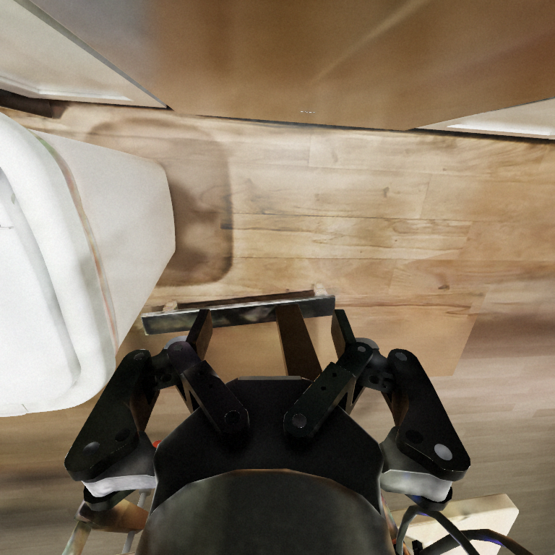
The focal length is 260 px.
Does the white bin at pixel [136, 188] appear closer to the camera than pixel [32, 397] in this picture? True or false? false
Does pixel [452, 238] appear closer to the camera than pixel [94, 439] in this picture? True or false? false
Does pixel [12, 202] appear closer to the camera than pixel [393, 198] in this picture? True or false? true
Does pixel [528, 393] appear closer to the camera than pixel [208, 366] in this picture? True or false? false
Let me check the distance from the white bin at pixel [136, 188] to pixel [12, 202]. roughly 0.301 meters
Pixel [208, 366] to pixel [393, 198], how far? roughly 0.933 meters
